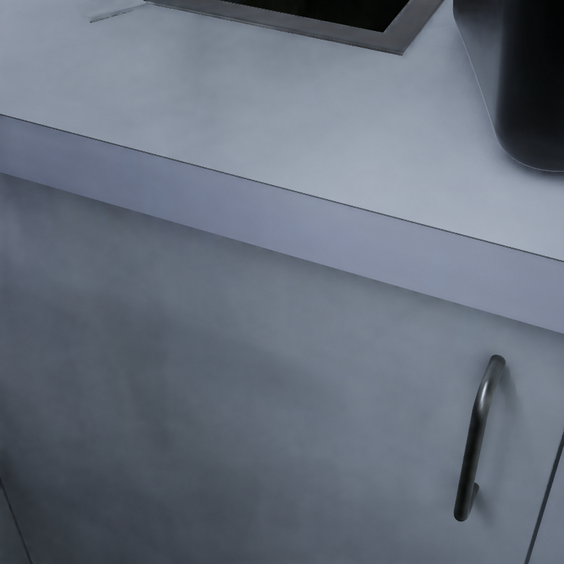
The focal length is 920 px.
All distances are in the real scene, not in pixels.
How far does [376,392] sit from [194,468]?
0.186m

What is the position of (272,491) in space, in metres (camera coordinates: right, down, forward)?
(-0.006, 0.138, 0.604)

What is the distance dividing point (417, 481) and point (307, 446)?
0.070 meters

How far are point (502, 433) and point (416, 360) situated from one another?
59mm

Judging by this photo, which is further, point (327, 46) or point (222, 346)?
point (222, 346)

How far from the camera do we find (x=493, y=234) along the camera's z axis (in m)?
0.373

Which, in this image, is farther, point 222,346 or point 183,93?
point 222,346

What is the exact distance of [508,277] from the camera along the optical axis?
1.235ft

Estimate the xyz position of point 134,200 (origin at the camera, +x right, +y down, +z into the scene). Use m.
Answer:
(-0.071, -0.040, 0.445)

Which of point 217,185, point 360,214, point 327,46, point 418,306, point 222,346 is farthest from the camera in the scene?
point 222,346

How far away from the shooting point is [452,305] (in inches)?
17.02

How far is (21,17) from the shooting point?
1.728 ft

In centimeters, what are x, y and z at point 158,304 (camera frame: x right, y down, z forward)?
(-7.2, 1.3, 53.1)

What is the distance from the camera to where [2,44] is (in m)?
0.502

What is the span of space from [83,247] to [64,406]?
0.171 meters

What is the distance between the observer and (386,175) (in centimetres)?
40.4

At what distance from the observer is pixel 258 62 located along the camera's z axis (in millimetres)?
482

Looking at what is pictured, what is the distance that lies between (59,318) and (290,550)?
0.750 feet

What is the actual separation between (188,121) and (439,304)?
0.487 ft

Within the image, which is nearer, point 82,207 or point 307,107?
point 307,107

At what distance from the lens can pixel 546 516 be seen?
499 mm

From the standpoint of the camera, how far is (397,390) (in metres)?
0.487

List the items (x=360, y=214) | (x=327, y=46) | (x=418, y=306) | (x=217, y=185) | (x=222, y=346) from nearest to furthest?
(x=360, y=214)
(x=217, y=185)
(x=418, y=306)
(x=327, y=46)
(x=222, y=346)
